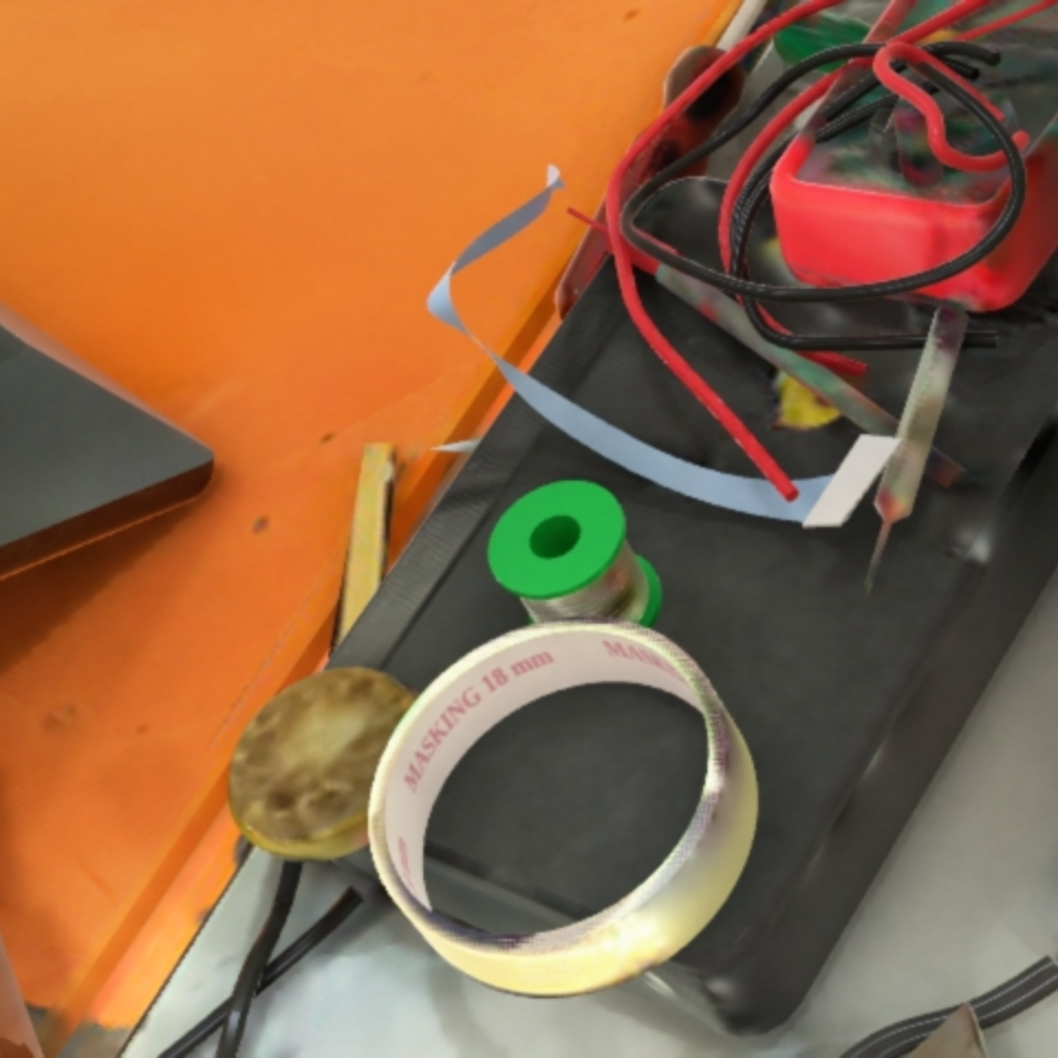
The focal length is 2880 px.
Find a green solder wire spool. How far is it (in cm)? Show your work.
Position in the image: (536, 556)
Edges: (487, 551), (634, 554)
Size in the image = √((634 − 487)² + (554 − 551)²) = 147 px
Real size ≈ 3.5 cm
Depth = focal length × real size ÷ size in the image = 2880 × 3.5 ÷ 147 = 68.6 cm
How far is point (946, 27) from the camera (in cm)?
77.2
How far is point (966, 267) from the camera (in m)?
0.675
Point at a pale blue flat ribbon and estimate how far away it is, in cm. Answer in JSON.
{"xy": [856, 470], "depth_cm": 67.3}
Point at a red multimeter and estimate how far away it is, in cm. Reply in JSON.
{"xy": [970, 203], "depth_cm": 69.7}
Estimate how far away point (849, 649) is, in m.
0.668
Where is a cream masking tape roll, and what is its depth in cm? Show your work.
Position in the image: (558, 651)
Edges: (418, 930), (711, 686)
Size in the image = √((711 − 418)² + (930 − 686)²) = 381 px
Real size ≈ 8.5 cm
Depth = focal length × real size ÷ size in the image = 2880 × 8.5 ÷ 381 = 64.3 cm
